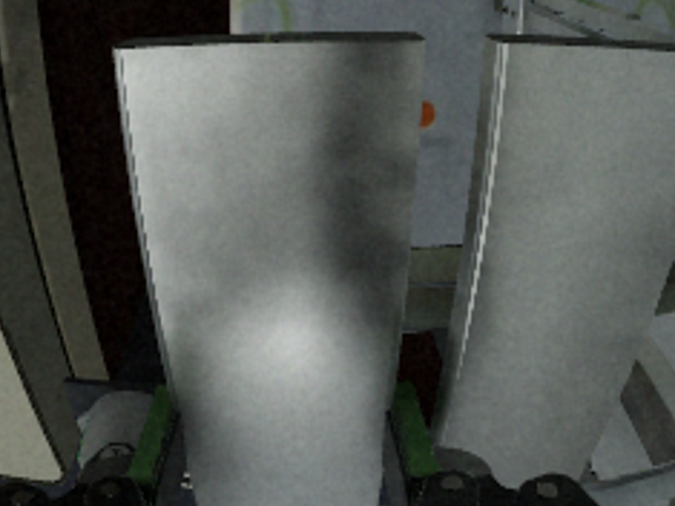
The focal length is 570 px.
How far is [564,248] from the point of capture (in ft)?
0.38

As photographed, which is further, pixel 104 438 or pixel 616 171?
pixel 104 438

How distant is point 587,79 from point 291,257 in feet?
0.22

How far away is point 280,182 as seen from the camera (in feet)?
0.34

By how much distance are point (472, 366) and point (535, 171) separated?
0.05 m

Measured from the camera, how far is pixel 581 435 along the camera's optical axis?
15.5 cm

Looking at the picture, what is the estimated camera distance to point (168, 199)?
0.10 metres

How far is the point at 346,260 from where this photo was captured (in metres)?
0.11

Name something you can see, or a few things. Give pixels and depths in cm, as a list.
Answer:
- silver metal folding stool (564,234): 11.5 cm

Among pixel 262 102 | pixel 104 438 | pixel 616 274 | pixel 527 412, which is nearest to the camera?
pixel 262 102

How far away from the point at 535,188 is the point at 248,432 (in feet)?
0.30

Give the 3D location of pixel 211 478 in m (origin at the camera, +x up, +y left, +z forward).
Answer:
(-0.065, 0.034, 0.152)

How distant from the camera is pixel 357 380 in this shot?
13.2cm

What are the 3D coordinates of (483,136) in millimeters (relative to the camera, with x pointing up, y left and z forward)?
(21, -28, 104)

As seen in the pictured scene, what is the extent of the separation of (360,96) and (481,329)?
6.2 cm

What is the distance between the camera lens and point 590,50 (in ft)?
0.31

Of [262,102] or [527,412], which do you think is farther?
[527,412]

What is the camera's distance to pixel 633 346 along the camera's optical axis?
137 millimetres
